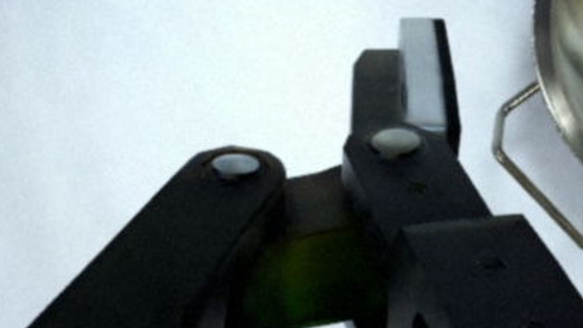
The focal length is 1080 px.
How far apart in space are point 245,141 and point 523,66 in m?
0.068

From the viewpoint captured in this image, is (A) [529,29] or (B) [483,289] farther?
(A) [529,29]

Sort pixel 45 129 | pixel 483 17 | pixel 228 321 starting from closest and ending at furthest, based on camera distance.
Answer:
pixel 228 321
pixel 483 17
pixel 45 129

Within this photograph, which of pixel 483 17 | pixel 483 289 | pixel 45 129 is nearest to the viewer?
pixel 483 289

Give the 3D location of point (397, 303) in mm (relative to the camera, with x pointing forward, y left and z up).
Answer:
(105, -10, -14)

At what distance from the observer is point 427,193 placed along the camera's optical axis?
0.114m

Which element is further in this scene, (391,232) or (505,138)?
(505,138)

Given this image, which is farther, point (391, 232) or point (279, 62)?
point (279, 62)

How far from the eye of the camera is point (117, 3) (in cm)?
24.5

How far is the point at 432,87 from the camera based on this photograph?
13.8 centimetres

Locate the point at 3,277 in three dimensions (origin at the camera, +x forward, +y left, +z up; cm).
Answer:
(28.8, 7.7, -3.0)

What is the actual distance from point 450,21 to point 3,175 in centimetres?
11.7

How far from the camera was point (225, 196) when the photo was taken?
0.114 m

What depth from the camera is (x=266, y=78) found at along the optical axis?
252 mm

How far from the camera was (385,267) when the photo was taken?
10.8cm

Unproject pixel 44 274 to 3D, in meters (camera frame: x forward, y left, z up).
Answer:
(0.287, 0.066, -0.029)

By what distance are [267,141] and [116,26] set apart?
0.147 ft

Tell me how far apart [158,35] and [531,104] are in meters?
0.088

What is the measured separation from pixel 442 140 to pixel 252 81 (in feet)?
0.434

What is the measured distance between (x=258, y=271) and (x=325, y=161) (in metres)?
0.145

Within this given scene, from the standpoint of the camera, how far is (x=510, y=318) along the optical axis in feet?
0.294

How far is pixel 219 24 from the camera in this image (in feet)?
0.807

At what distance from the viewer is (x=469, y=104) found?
25.1cm
